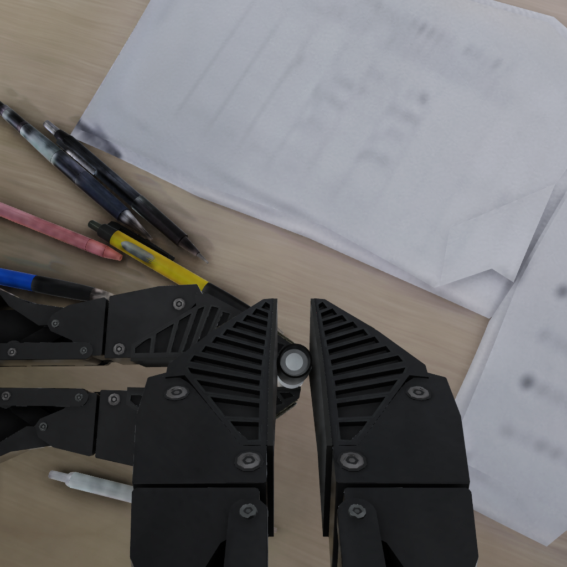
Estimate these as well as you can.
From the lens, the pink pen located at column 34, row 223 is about 359 mm away.
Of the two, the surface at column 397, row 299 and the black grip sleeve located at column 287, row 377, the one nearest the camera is the black grip sleeve located at column 287, row 377.
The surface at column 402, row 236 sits 364 mm from the camera.
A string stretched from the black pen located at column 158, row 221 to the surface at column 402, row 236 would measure 161 mm.
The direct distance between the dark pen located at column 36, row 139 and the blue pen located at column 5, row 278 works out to 98 mm.
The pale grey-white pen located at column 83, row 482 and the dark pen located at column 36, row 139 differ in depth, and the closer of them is the pale grey-white pen.
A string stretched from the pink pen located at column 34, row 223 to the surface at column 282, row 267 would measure 166 mm.
